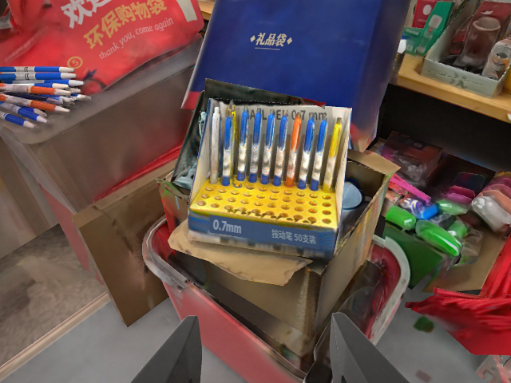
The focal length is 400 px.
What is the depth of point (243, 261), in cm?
45.6
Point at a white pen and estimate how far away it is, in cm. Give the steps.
Location: (215, 152)
Edge pixels: (213, 183), (216, 107)
Apparent size = sqrt((216 - 213)^2 + (183 - 107)^2) = 76 px
Actual size: about 9.7 cm
Depth = focal length * actual size / apparent size = 400 * 9.7 / 76 = 51.1 cm
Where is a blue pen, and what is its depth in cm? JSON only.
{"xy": [33, 76], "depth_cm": 55.2}
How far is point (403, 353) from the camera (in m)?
0.796
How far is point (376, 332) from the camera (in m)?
0.569
